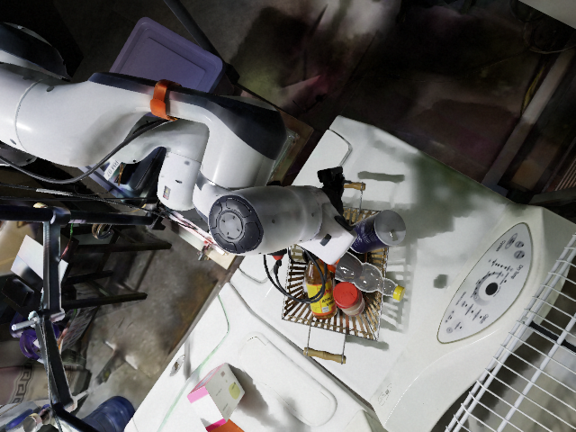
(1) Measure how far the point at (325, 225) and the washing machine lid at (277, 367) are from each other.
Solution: Approximately 63.6 centimetres.
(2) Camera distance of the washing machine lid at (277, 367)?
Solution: Approximately 86.8 centimetres.
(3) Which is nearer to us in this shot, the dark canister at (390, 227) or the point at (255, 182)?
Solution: The point at (255, 182).
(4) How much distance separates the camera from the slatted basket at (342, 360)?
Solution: Approximately 70.3 centimetres.
